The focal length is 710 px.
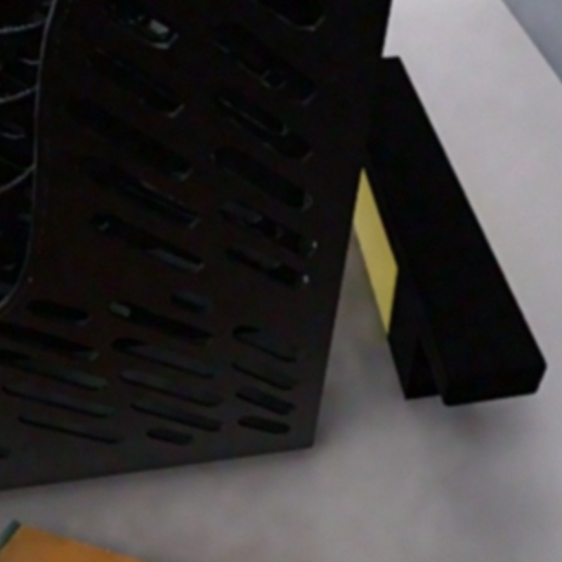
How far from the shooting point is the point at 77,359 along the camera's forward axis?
0.306m

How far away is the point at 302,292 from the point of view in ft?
0.952

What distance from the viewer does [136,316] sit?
412 mm

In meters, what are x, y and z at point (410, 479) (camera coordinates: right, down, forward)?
(0.068, 0.102, 0.382)

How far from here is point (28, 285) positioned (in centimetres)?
26.8

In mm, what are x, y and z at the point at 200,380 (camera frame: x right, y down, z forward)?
(-35, 44, 329)

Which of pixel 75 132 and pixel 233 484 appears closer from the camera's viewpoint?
pixel 75 132

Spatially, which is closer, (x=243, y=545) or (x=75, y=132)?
(x=75, y=132)

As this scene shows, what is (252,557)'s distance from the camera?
0.359 m

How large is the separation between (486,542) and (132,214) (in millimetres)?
242

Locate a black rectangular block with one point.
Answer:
(444, 257)

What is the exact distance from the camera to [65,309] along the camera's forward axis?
400mm

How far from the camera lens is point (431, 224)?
37.3 cm

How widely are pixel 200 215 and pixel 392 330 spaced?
0.200m

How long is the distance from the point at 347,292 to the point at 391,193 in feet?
0.311

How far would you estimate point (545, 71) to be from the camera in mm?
631

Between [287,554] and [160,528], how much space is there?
6.4 centimetres
